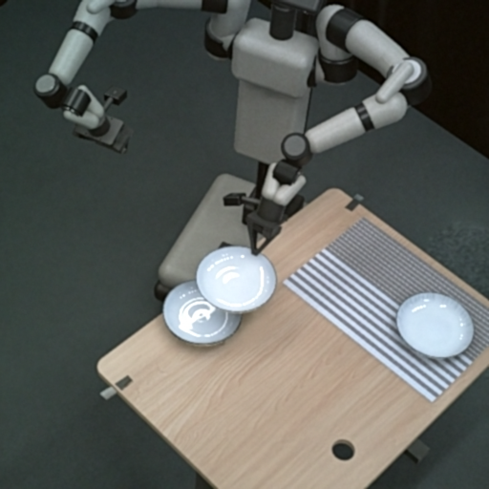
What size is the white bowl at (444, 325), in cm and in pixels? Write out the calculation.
Real size ≈ 17.7 cm
Opposite edges: (407, 297), (462, 352)
Size in the image = √((462 − 407)² + (352 − 297)²) = 78 px
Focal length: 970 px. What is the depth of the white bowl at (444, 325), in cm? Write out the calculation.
Depth = focal length × real size / size in the image = 970 × 17.7 / 78 = 220.1 cm
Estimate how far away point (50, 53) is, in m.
3.761
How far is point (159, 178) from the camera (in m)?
3.393
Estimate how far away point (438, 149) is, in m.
3.577
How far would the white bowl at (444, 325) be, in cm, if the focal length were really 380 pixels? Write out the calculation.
Depth = focal length × real size / size in the image = 380 × 17.7 / 78 = 86.2 cm
